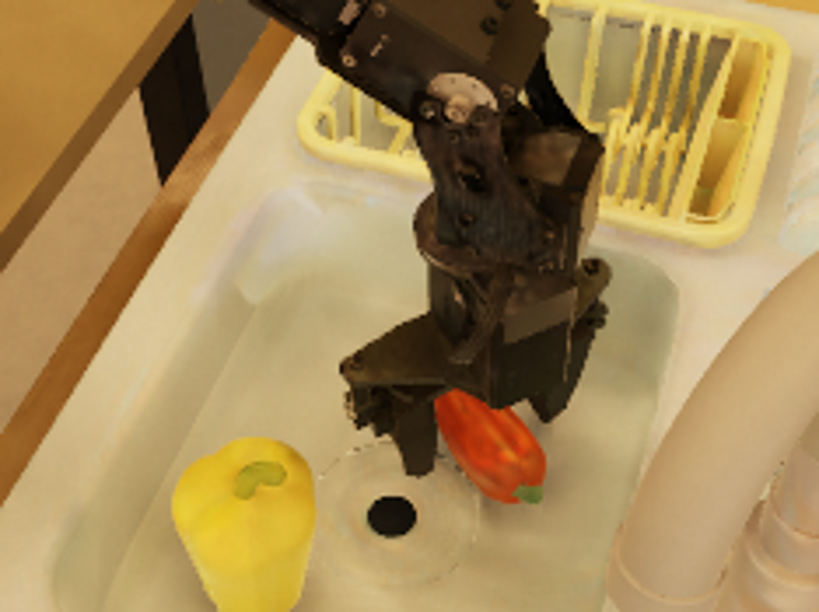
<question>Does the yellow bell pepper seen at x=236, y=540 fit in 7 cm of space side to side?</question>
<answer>yes</answer>
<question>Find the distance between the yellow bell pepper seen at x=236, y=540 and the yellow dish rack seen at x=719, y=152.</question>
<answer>25.8 cm</answer>
